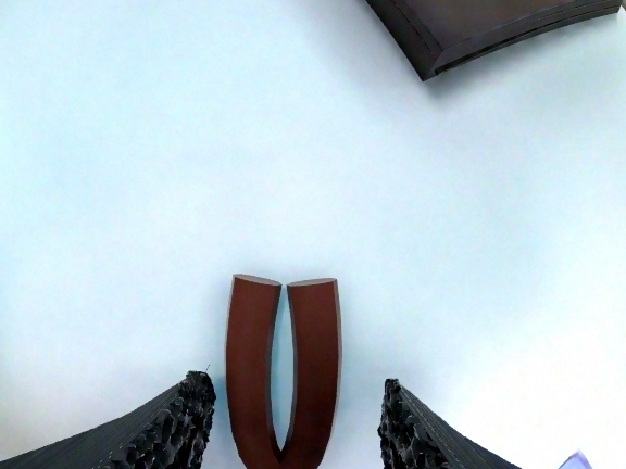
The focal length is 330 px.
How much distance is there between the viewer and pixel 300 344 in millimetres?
93

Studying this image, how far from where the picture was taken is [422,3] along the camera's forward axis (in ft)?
0.264

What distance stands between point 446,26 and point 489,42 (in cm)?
2.6

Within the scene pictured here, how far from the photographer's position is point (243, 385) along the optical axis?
9.2cm

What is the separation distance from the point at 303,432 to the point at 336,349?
0.100 feet

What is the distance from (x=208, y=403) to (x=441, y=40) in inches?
5.00

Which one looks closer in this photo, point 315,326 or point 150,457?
point 150,457

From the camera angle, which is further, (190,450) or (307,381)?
(307,381)

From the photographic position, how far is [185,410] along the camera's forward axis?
7.0 centimetres

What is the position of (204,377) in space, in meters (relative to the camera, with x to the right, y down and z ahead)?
(-0.031, 0.041, 0.086)

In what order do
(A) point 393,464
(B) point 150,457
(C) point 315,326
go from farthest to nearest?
(C) point 315,326
(A) point 393,464
(B) point 150,457

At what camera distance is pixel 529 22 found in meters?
0.088

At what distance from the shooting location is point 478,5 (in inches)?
3.17

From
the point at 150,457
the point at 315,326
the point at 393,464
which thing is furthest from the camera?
the point at 315,326

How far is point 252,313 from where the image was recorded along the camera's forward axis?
9.2 centimetres

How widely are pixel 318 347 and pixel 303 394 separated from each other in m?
0.016

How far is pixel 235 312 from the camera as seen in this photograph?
0.303 ft

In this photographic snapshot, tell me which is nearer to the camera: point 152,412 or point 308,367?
point 152,412

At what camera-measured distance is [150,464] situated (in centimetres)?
4.9

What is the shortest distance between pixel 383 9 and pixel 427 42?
24mm

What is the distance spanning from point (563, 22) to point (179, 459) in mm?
216

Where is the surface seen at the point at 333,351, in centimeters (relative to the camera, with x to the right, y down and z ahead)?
(0.6, 3.4, 9.3)

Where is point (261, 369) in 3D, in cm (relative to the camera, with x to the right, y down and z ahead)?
(-1.5, 4.0, 9.3)
